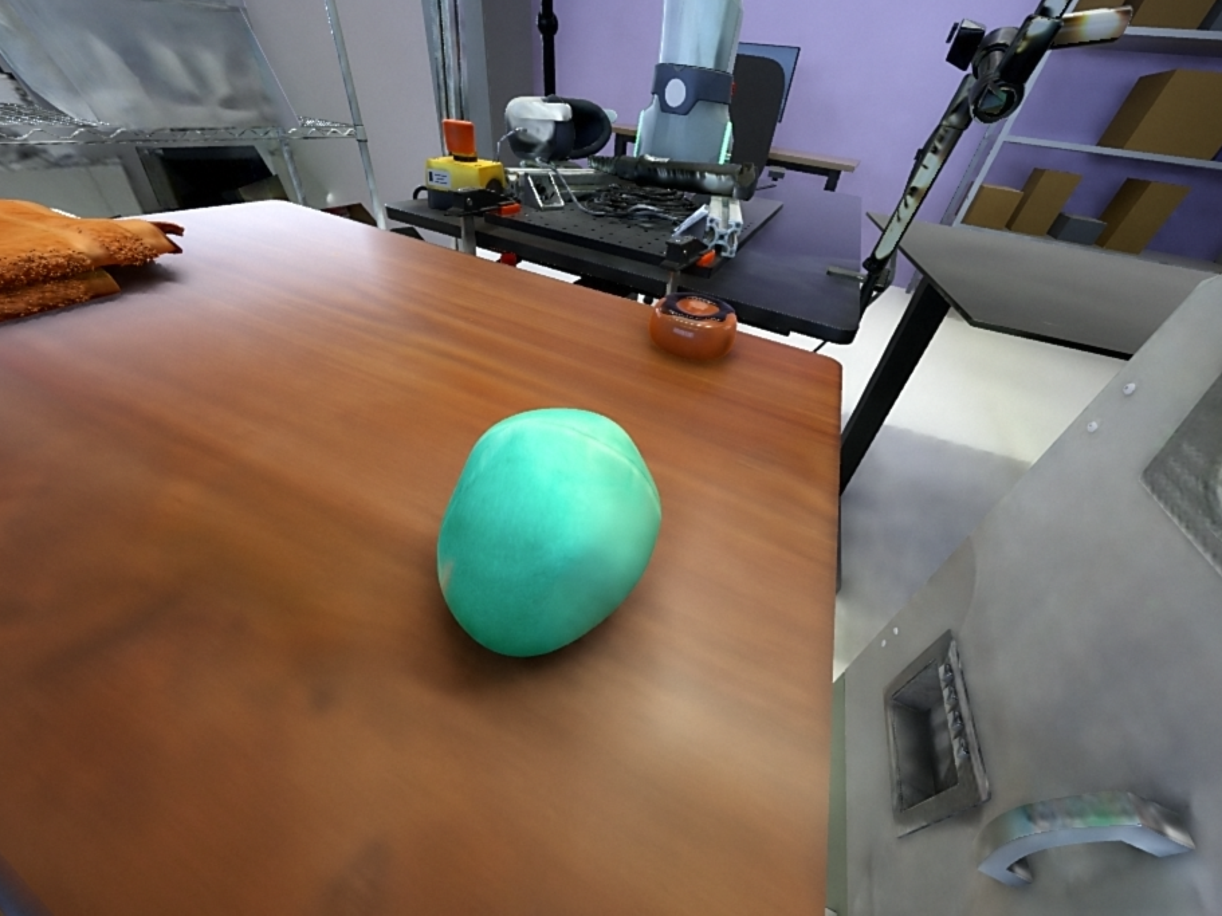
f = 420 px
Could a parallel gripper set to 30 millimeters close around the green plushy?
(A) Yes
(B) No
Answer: (B)
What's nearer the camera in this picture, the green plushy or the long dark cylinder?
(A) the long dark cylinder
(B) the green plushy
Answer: (B)
